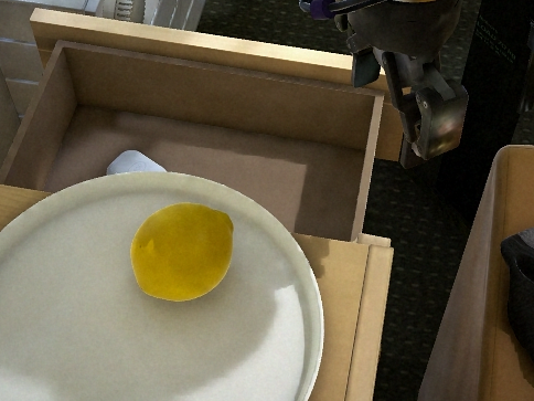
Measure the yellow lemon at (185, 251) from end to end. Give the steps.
Real size ≈ 7.1 cm
Endpoints: (130, 249), (231, 254)
Apparent size = √((231 - 130)² + (254 - 249)²) = 101 px
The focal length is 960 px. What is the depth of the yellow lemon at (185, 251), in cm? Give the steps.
Depth = focal length × real size / apparent size = 960 × 7.1 / 101 = 67.5 cm
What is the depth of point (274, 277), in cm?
72.0
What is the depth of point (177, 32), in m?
0.953
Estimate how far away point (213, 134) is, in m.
1.022
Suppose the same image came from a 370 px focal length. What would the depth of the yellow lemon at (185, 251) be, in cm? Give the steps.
Depth = focal length × real size / apparent size = 370 × 7.1 / 101 = 26.0 cm
